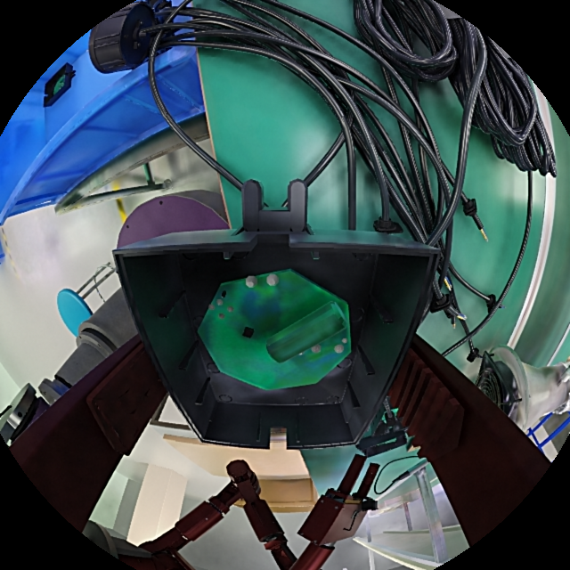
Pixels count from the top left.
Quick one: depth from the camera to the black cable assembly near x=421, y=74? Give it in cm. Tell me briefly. The black cable assembly near x=421, y=74 sits about 8 cm away.
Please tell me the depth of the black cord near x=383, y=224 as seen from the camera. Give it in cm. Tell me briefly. The depth is 15 cm.
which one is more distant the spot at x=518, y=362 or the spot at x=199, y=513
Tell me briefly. The spot at x=199, y=513 is further.
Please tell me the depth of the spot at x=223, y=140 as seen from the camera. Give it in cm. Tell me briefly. Its depth is about 13 cm.
